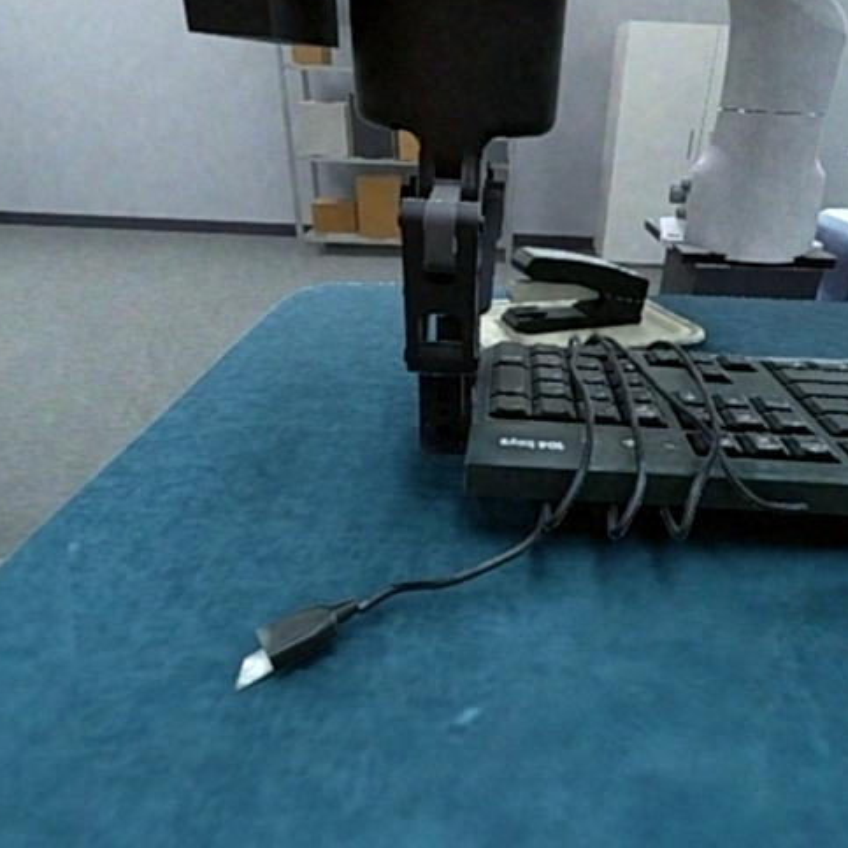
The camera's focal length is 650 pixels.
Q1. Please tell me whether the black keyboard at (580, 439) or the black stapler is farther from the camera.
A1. The black stapler.

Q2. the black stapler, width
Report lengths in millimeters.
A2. 54 millimeters.

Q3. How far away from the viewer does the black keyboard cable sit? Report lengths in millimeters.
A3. 202 millimeters.

